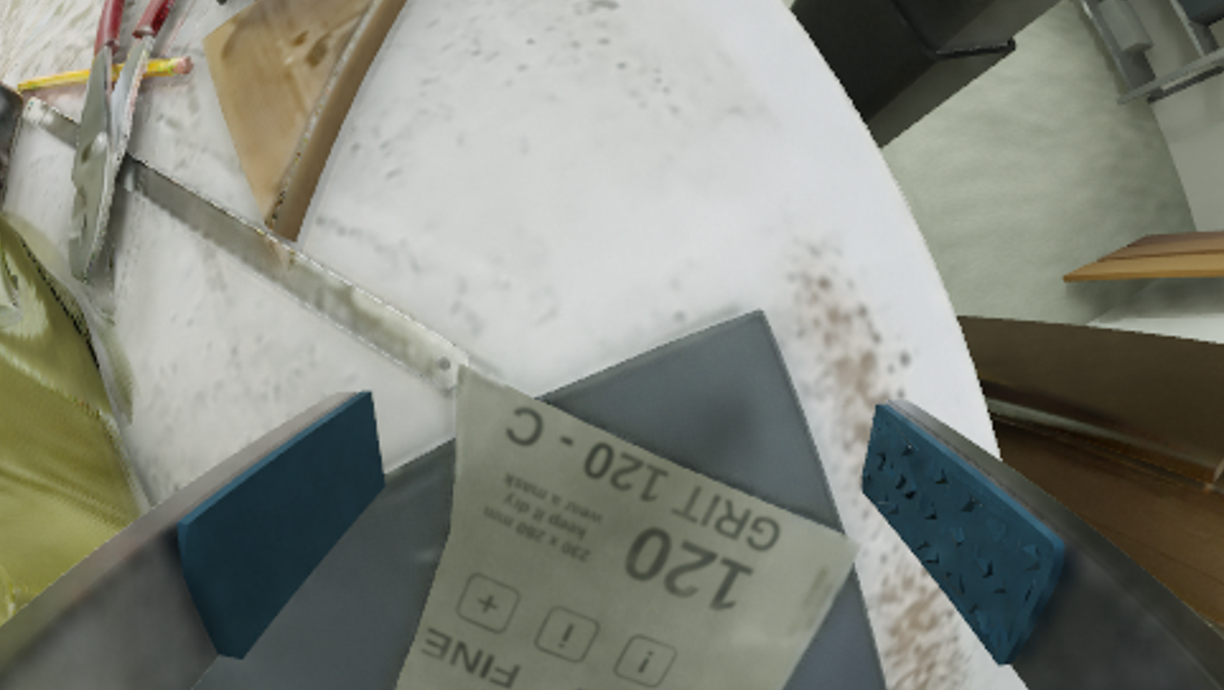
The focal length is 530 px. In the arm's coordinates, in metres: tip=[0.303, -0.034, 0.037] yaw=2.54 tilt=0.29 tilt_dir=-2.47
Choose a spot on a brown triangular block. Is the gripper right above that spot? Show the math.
Brown triangular block: pixel (329, 24)
Spot straight below the gripper: (605, 426)
Gap right in the image ≈ -0.091 m
Gap up in the image ≈ 0.128 m
Image right, in the arm's axes = (cos(yaw), sin(yaw)) = (cos(2.54), sin(2.54)) = (-0.824, 0.566)
Image up, in the arm's axes = (-sin(yaw), cos(yaw)) = (-0.566, -0.824)
Move = gap right * image right + gap up * image up = -0.091 * (-0.824, 0.566) + 0.128 * (-0.566, -0.824) = (0.003, -0.157) m
Goal = tip + move = (0.303, -0.034) + (0.003, -0.157) = (0.306, -0.191) m
Length of the move = sqrt(0.003^2 + (-0.157)^2) = 0.157 m
Lined up (within 0.02 m)? 0.157 >= 0.02, so no
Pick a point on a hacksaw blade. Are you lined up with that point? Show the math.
Hacksaw blade: pixel (296, 273)
Spot straight below the gripper: (605, 426)
Gap right in the image ≈ -0.097 m
Gap up in the image ≈ 0.045 m
Image right, in the arm's axes = (cos(yaw), sin(yaw)) = (cos(2.54), sin(2.54)) = (-0.824, 0.566)
Image up, in the arm's axes = (-sin(yaw), cos(yaw)) = (-0.566, -0.824)
Move = gap right * image right + gap up * image up = -0.097 * (-0.824, 0.566) + 0.045 * (-0.566, -0.824) = (0.054, -0.092) m
Goal = tip + move = (0.303, -0.034) + (0.054, -0.092) = (0.357, -0.126) m
Length of the move = sqrt(0.054^2 + (-0.092)^2) = 0.107 m
Lined up (within 0.02 m)? 0.107 >= 0.02, so no
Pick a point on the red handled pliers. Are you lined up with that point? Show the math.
Red handled pliers: pixel (103, 123)
Spot straight below the gripper: (605, 426)
Gap right in the image ≈ -0.199 m
Gap up in the image ≈ 0.116 m
Image right, in the arm's axes = (cos(yaw), sin(yaw)) = (cos(2.54), sin(2.54)) = (-0.824, 0.566)
Image up, in the arm's axes = (-sin(yaw), cos(yaw)) = (-0.566, -0.824)
Move = gap right * image right + gap up * image up = -0.199 * (-0.824, 0.566) + 0.116 * (-0.566, -0.824) = (0.098, -0.208) m
Goal = tip + move = (0.303, -0.034) + (0.098, -0.208) = (0.401, -0.242) m
Length of the move = sqrt(0.098^2 + (-0.208)^2) = 0.230 m
Lined up (within 0.02 m)? 0.230 >= 0.02, so no
